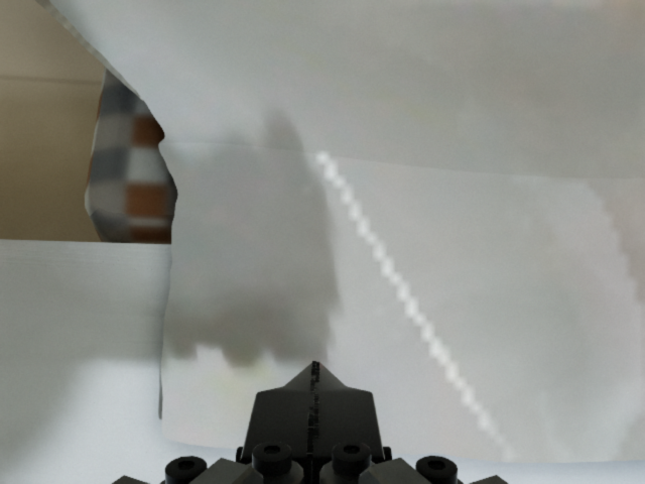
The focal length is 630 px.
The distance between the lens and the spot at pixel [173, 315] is twenty centimetres.
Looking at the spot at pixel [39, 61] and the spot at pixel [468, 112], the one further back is the spot at pixel [39, 61].
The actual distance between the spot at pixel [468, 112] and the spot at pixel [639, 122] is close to seven centimetres.
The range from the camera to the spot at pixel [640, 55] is twenty-six centimetres.
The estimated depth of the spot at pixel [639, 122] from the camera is twenty-four centimetres.
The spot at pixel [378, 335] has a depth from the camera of twenty centimetres.
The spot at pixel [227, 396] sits nineteen centimetres from the camera.
